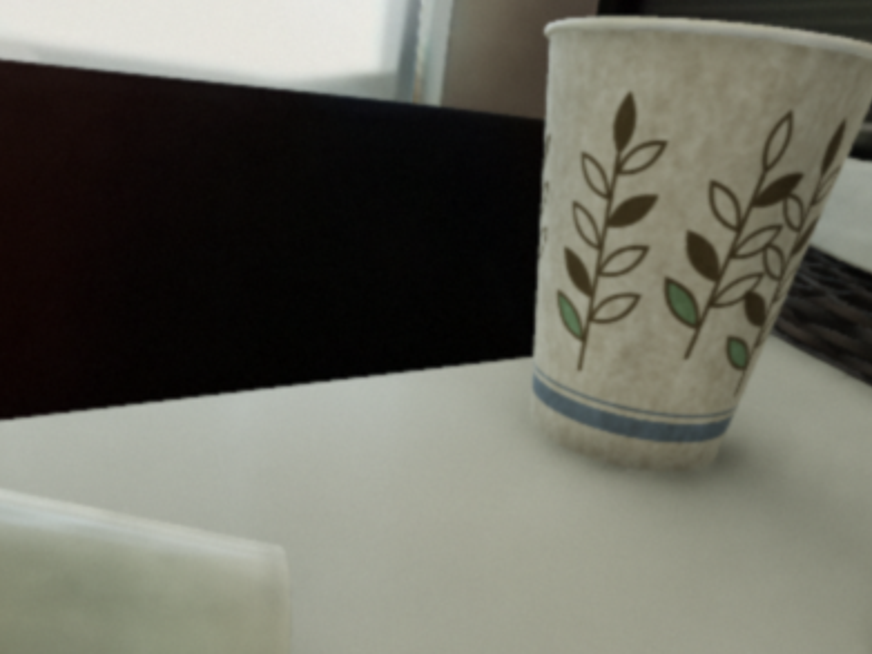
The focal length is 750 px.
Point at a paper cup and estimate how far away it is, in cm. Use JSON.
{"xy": [725, 117], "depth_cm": 17.1}
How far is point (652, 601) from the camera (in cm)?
15.8
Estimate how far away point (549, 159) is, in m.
0.209
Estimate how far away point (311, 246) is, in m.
0.794
